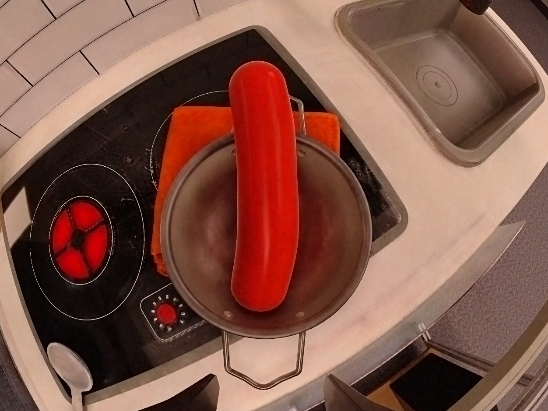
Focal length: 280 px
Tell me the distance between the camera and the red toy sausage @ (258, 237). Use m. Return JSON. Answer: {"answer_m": 0.109}
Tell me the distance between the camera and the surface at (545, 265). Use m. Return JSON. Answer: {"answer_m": 0.776}
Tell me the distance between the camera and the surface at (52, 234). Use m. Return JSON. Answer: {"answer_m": 0.153}
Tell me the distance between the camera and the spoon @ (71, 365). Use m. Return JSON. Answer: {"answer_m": 0.130}
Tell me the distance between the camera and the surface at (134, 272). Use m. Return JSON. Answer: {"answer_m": 0.149}
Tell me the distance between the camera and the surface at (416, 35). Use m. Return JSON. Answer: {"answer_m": 0.272}
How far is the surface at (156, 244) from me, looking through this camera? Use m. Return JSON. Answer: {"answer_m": 0.148}
